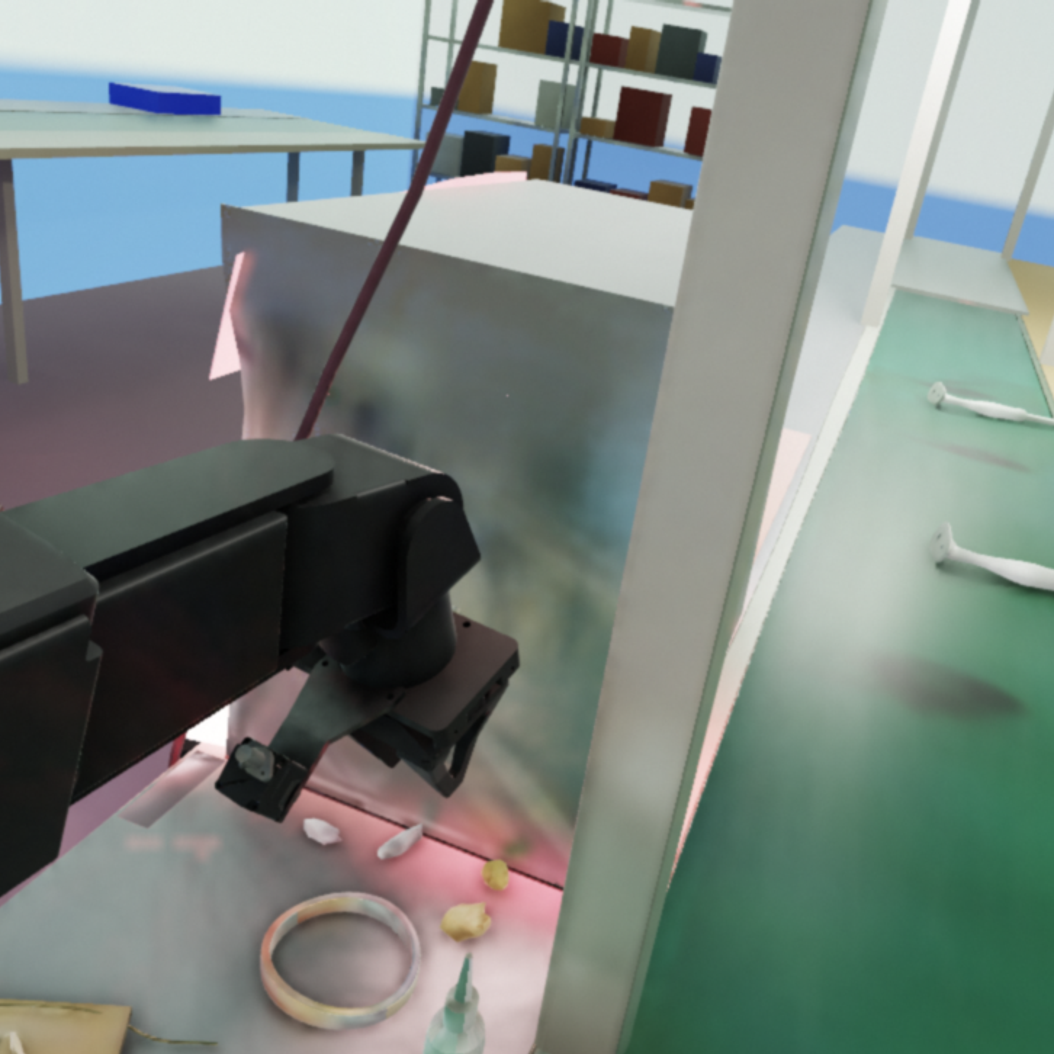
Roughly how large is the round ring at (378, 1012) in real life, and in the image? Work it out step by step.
True span ≈ 8.4 cm
Edges: (259, 961), (419, 961)
Span in the image = 419 - 259 = 160 px
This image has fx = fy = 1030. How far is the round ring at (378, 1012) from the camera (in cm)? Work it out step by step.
Distance from the camera = focal length × true span / span in the image = 1030 × 8.4 / 160 = 54.1 cm
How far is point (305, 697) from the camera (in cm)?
46.8
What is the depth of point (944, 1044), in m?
0.590
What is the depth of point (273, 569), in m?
0.349
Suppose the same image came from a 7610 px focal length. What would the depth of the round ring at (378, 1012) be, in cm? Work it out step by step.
Distance from the camera = focal length × true span / span in the image = 7610 × 8.4 / 160 = 399.5 cm
